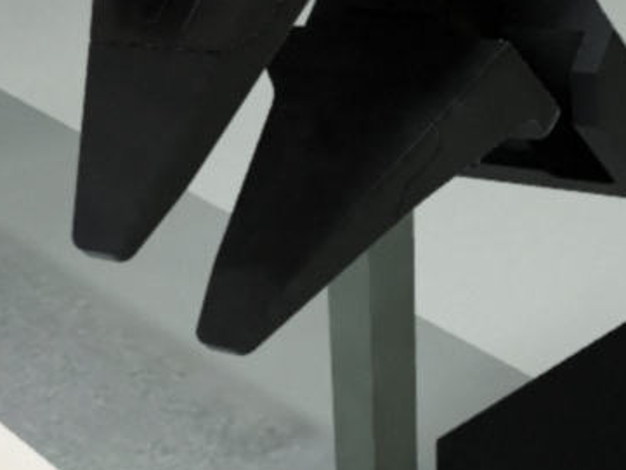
the spot at pixel (495, 366) depth (from camera) (metres)	1.72
range to the spot at pixel (505, 224) (metres)	1.94
the spot at pixel (578, 297) distance from lens (metres)	1.81
